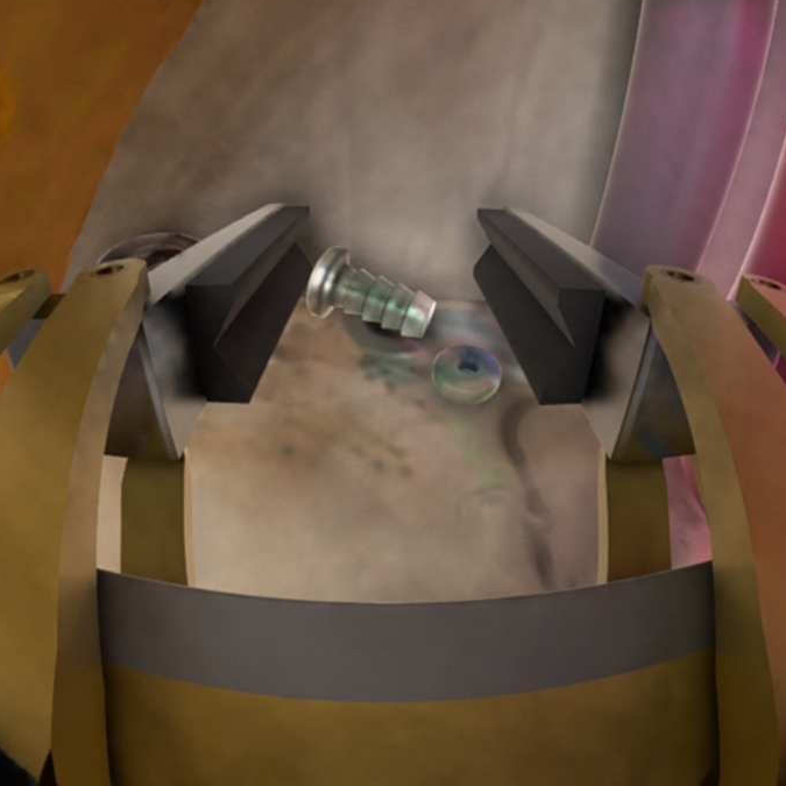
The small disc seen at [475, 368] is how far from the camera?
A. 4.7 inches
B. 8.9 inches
A

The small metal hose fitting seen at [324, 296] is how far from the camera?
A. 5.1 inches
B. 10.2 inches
A

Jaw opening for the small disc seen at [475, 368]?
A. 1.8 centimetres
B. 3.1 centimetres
A

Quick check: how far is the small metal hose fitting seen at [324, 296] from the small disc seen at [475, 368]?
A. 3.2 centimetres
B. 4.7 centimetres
B

